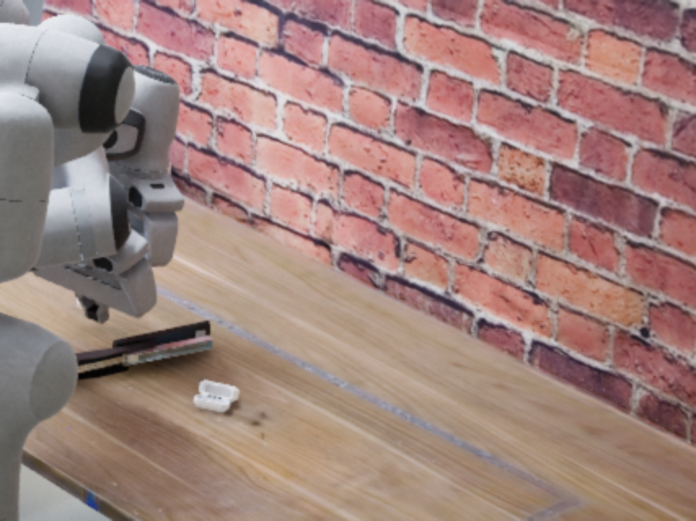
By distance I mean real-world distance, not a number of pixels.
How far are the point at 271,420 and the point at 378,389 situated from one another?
0.186 metres

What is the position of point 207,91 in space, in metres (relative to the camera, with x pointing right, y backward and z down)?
(-0.223, -4.257, -0.268)

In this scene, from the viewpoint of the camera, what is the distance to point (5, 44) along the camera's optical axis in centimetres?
301.9

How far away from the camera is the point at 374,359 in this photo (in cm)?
385.8

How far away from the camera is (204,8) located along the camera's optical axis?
13.808ft

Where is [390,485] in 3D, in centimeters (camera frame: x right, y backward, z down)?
(5.6, -352.2, 29.7)

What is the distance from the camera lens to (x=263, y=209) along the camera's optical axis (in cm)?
422.6

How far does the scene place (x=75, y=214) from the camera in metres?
3.369

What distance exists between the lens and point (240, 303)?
3.995 m

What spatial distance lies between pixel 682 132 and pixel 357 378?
0.591 meters

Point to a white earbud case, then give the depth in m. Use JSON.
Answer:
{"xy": [212, 391], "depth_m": 3.702}

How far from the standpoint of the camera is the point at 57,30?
3119 millimetres

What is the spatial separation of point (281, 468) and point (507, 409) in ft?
1.231

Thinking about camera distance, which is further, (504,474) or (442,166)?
(442,166)

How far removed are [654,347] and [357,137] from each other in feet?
1.971

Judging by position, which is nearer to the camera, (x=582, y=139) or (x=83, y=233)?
(x=83, y=233)

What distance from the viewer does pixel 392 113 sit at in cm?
395.9
